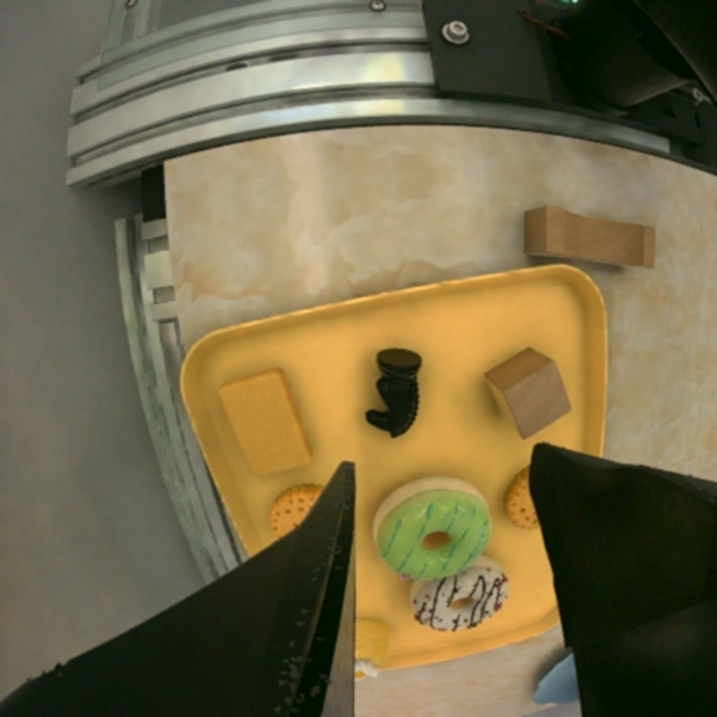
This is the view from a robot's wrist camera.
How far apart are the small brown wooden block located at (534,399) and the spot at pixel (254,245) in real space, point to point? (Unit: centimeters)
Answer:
Looks like 15.2 cm.
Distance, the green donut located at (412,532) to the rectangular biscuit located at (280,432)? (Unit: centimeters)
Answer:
roughly 8.6 cm
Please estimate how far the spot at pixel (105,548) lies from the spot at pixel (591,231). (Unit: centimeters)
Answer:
It's about 33.6 cm.
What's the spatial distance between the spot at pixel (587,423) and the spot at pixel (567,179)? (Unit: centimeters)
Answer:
Looks like 14.1 cm.
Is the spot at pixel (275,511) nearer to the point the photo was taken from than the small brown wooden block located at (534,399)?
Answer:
No
